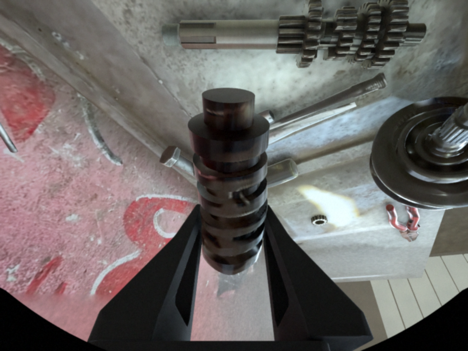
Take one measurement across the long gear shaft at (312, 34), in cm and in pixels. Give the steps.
Real span ≈ 20.8 cm
Edges: (161, 34), (424, 34)
Span in pixels = 424 − 161 = 263 px
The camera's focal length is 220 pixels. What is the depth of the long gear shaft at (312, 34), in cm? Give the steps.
Distance = focal length × real span / span in pixels = 220 × 20.8 / 263 = 17.4 cm
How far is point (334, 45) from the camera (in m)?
0.173
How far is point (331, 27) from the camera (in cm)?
16.8
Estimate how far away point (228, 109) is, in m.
0.082
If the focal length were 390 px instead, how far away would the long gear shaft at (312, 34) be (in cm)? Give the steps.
Distance = focal length × real span / span in pixels = 390 × 20.8 / 263 = 30.8 cm
